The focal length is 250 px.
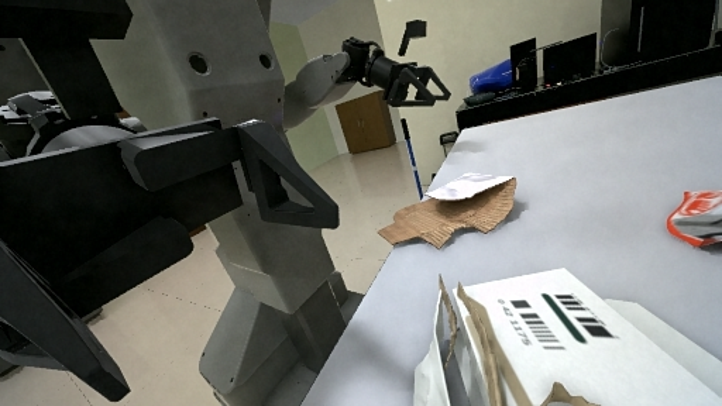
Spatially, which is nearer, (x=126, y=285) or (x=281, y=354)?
(x=126, y=285)

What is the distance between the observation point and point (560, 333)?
103 millimetres

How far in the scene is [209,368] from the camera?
0.69 metres

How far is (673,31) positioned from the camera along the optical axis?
3.148 feet

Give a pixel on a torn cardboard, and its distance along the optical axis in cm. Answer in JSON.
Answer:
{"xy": [454, 212], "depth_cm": 28.3}

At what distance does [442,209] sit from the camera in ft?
0.98

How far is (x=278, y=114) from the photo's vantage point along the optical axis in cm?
51.5

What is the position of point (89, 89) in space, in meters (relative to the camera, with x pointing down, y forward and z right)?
(-0.053, 0.116, -0.127)

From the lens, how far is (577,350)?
9.6 cm

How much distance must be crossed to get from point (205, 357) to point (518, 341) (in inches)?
35.72

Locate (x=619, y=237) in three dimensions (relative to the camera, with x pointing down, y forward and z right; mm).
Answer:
(26, 183, 191)

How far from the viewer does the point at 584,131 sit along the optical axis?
409mm

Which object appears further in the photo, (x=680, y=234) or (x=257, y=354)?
(x=257, y=354)

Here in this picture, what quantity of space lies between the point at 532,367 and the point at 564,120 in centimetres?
58.2

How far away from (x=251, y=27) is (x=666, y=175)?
1.917ft

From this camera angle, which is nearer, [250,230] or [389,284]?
[389,284]

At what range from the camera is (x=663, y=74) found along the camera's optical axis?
0.98 meters

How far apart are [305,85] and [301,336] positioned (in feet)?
2.08
